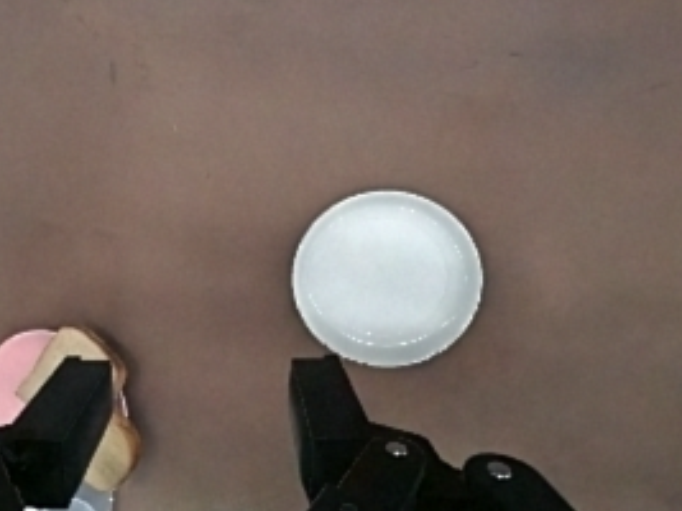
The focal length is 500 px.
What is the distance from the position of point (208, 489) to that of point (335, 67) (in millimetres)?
524

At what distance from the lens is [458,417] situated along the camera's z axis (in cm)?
58.1

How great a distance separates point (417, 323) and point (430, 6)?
0.31 meters

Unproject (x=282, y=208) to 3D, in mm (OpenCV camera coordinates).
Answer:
(-79, -52, 532)

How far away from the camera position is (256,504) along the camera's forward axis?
61.2 cm

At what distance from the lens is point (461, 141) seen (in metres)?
0.52

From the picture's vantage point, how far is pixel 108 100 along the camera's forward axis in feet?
1.66

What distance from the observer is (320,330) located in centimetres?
54.5

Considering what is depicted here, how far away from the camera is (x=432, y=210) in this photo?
1.698 feet

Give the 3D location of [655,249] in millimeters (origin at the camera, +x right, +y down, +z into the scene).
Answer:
(268, -6, 539)

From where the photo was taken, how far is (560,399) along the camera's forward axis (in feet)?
1.88

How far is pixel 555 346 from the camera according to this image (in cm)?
56.1
